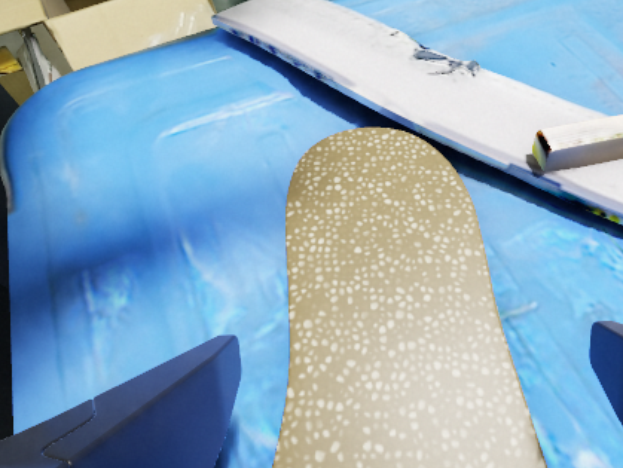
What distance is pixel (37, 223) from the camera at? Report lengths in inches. 7.8 inches
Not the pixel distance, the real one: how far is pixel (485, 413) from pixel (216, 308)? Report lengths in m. 0.093 metres
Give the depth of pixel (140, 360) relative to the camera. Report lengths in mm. 162 millimetres
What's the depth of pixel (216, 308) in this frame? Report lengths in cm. 16.7 centimetres
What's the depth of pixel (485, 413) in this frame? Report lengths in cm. 11.9 centimetres
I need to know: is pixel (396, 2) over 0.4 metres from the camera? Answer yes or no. no
